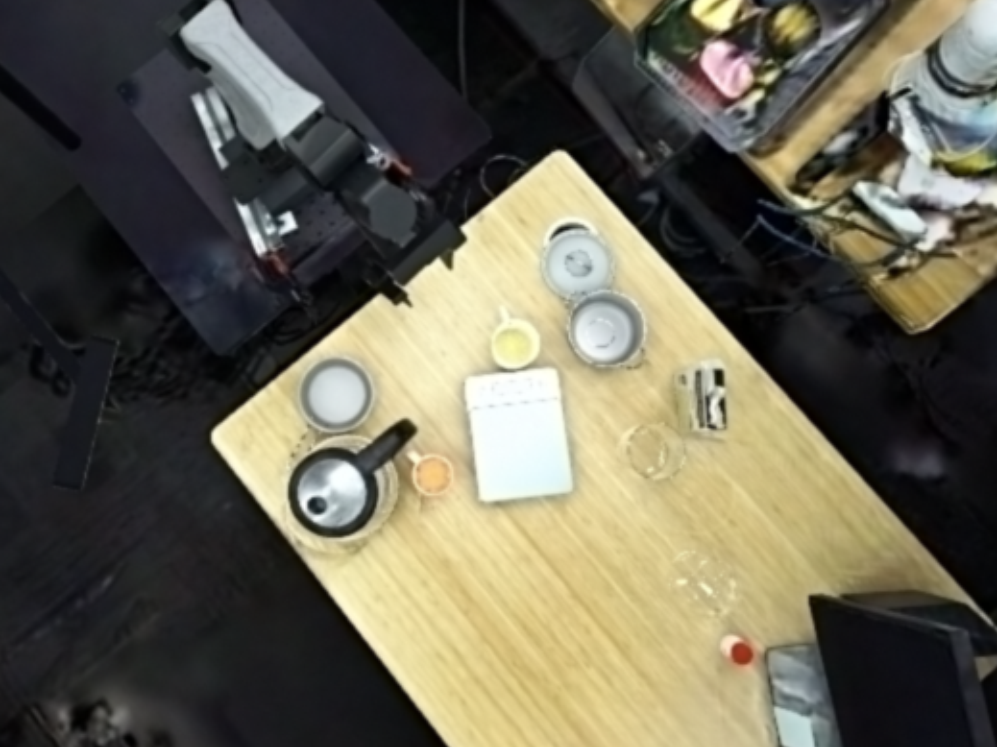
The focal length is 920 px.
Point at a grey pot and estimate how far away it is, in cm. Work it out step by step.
Position in the image: (613, 319)
Endpoints: (566, 329), (645, 329)
Size in pixels = 645 − 566 = 79 px
True size ≈ 12.3 cm
Distance = focal length × true size / size in pixels = 920 × 12.3 / 79 = 143.2 cm
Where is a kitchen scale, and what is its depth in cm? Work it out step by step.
Position in the image: (508, 413)
Endpoints: (511, 372), (526, 497)
Size in pixels = √((526 − 511)² + (497 − 372)²) = 126 px
True size ≈ 19.5 cm
Distance = focal length × true size / size in pixels = 920 × 19.5 / 126 = 142.4 cm
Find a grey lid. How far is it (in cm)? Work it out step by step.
Position in the image: (559, 264)
Endpoints: (543, 277), (610, 249)
Size in pixels = √((610 − 543)² + (277 − 249)²) = 73 px
True size ≈ 12.0 cm
Distance = focal length × true size / size in pixels = 920 × 12.0 / 73 = 151.2 cm
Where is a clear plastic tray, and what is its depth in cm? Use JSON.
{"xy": [777, 100], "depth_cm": 160.6}
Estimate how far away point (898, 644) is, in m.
1.06
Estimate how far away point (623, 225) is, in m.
1.52
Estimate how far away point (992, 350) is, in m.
2.23
